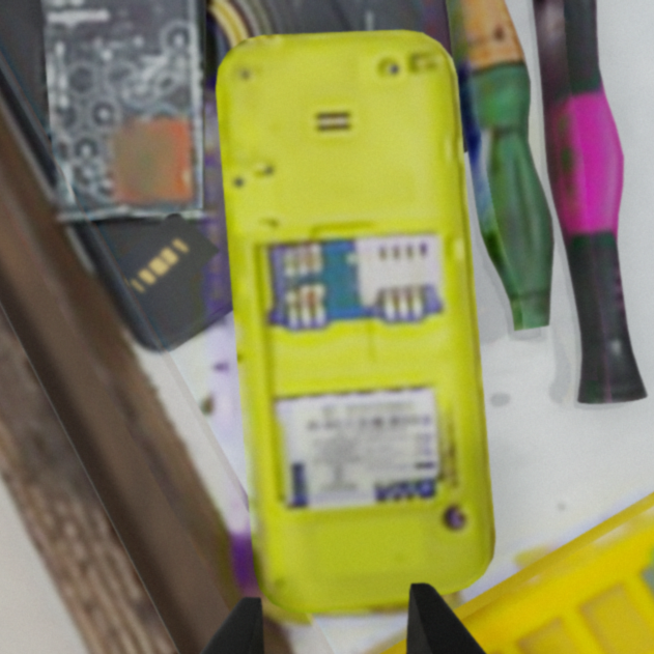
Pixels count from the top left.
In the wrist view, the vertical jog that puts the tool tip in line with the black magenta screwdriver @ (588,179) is 2 in up.
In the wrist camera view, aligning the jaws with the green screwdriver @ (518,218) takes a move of 1 in right and 2 in up.
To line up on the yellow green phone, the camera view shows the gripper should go up.
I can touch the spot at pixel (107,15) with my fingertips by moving 2 in left, 3 in up and 3 in forward.
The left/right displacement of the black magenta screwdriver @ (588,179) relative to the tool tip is 2 in right.
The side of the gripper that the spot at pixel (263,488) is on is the left.
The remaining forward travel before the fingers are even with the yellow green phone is 2 in.
